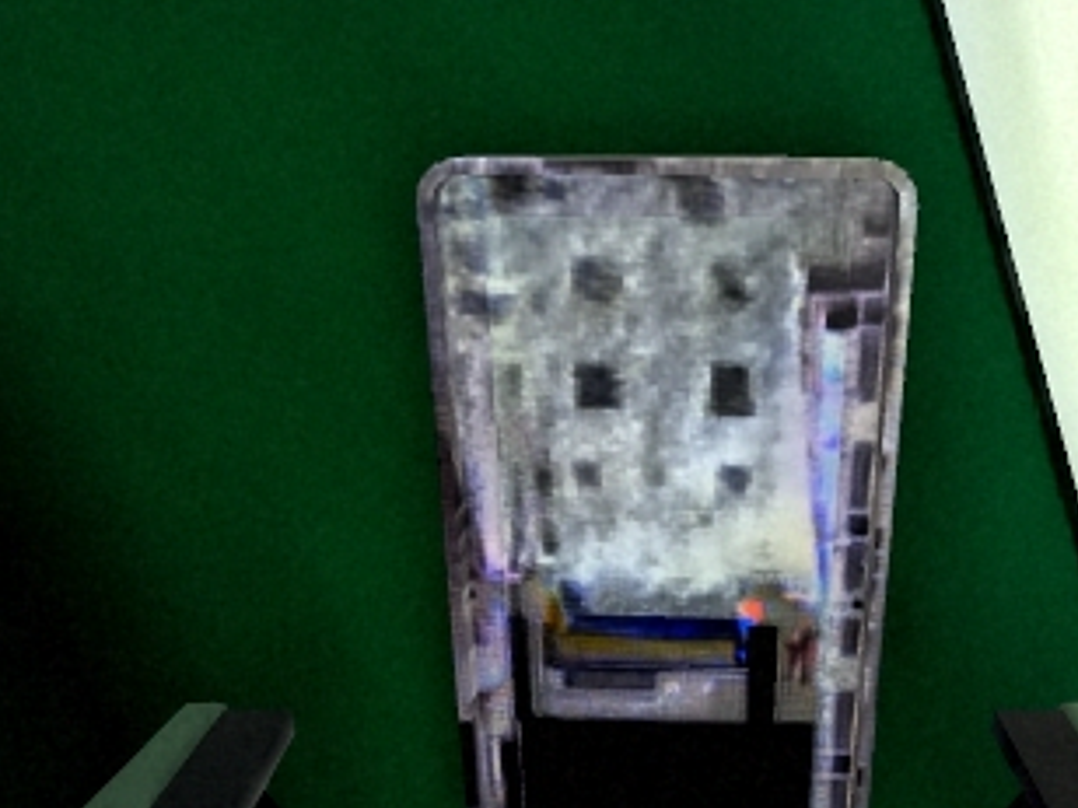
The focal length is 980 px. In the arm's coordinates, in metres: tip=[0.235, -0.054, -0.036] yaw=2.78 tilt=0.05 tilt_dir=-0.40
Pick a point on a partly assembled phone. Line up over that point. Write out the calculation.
Partly assembled phone: at (659, 316)
Going straight down, the gripper lands at: (652, 672)
Offset right in the picture ~ 0.001 m
Offset up in the picture ~ 0.049 m
Picture right, in the arm's axes = (cos(yaw), sin(yaw)) = (cos(2.78), sin(2.78)) = (-0.935, 0.354)
Picture up, in the arm's axes = (-sin(yaw), cos(yaw)) = (-0.354, -0.935)
Move = offset right * picture right + offset up * picture up = 0.001 * (-0.935, 0.354) + 0.049 * (-0.354, -0.935) = (-0.018, -0.045) m
New position = tip + move = (0.235, -0.054) + (-0.018, -0.045) = (0.217, -0.099) m
Distance to move = sqrt((-0.018)**2 + (-0.045)**2) = 0.048 m
Lined up before moving (within 0.02 m)? 0.048 >= 0.02, so no
